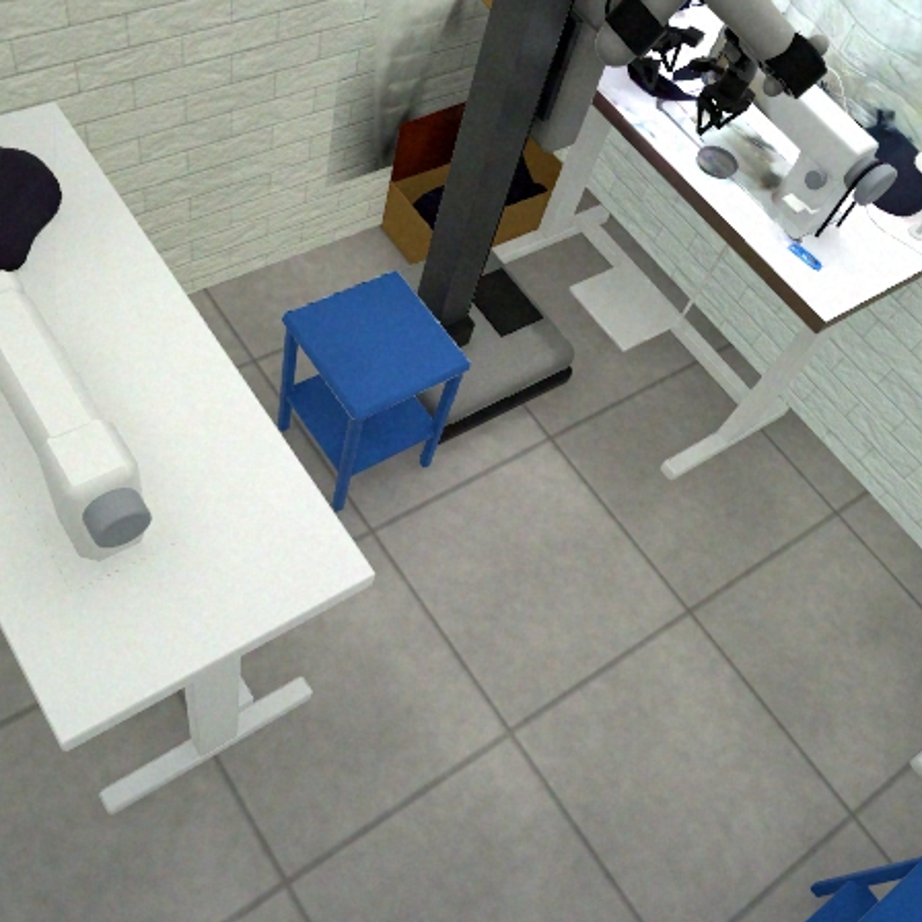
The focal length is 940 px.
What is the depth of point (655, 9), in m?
1.611
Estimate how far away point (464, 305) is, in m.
2.355
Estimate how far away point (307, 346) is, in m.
2.064
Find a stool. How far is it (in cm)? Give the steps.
Location: (369, 322)
Edge pixels: (325, 296), (403, 452)
Size in the image = √((403 − 325)² + (452 − 296)²) = 174 px
Real size ≈ 42.9 cm
Depth = focal length × real size ÷ size in the image = 940 × 42.9 ÷ 174 = 231.8 cm
